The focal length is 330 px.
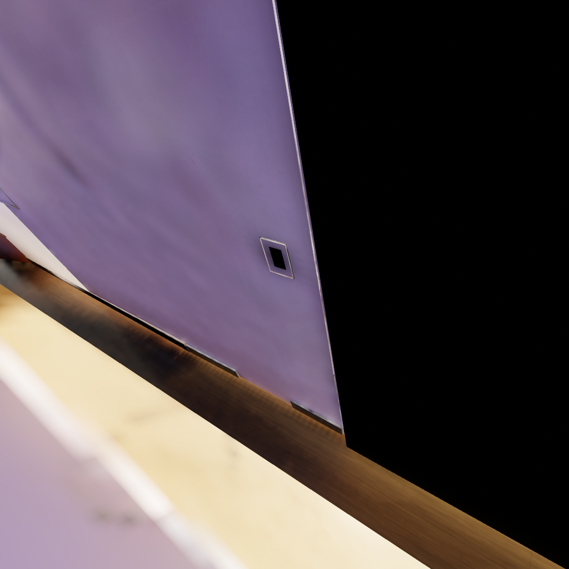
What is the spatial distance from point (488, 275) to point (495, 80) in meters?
0.26

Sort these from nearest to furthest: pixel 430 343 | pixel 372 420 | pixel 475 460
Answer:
pixel 430 343, pixel 475 460, pixel 372 420

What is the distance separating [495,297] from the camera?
0.50m

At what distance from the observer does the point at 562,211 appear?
0.37 metres

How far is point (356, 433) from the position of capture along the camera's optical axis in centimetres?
137.4

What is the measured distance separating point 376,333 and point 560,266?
386 mm

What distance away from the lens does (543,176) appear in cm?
35.6

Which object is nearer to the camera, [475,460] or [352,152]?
[352,152]

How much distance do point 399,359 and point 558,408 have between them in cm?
29.4

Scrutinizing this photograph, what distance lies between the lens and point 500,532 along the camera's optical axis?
1304 millimetres

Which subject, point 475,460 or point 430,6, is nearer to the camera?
point 430,6

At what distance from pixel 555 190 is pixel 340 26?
11.63 inches

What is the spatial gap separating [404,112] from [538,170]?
15.8 centimetres

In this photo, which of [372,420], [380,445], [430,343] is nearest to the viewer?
[430,343]

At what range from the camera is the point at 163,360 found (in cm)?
216.7

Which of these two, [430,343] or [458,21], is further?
[430,343]

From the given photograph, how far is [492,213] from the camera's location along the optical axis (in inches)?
16.34

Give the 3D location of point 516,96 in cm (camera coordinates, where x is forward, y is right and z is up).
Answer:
(32.0, 22.6, 18.3)

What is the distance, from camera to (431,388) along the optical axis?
79.8 cm

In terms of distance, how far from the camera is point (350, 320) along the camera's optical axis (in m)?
0.77

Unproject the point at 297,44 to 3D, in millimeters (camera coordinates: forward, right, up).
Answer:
(393, 15, 287)

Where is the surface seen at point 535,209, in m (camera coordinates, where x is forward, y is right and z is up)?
(0.385, 0.293, 0.088)

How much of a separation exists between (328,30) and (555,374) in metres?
0.62
